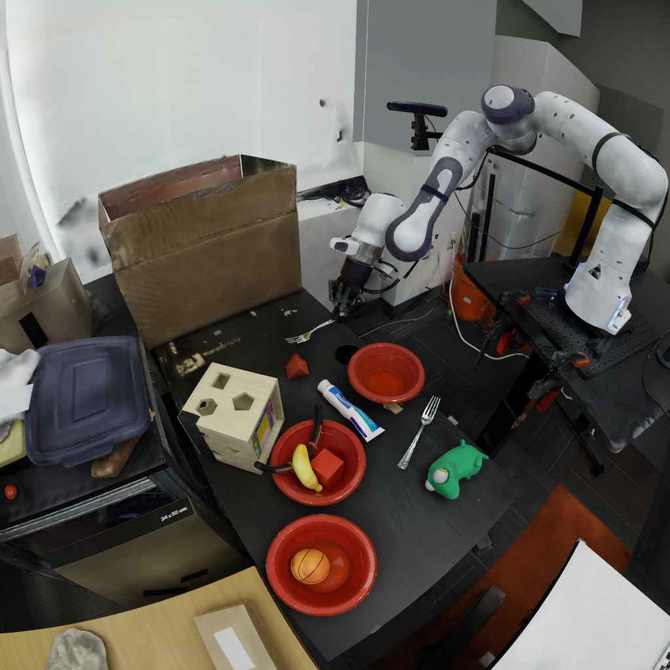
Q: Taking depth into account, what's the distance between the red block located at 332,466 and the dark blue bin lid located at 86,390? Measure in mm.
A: My estimate is 525 mm.
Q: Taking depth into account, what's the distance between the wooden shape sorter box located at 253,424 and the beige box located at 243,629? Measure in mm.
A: My estimate is 335 mm.
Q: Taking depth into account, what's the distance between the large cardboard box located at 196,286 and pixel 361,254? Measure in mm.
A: My estimate is 433 mm.
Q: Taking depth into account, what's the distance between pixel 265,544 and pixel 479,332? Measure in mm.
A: My estimate is 1905 mm.
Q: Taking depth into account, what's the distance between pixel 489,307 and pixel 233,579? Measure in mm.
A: My estimate is 2300 mm.
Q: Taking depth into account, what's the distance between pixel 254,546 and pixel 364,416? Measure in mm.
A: My estimate is 337 mm.
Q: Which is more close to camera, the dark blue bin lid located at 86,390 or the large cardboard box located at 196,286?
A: It's the dark blue bin lid.
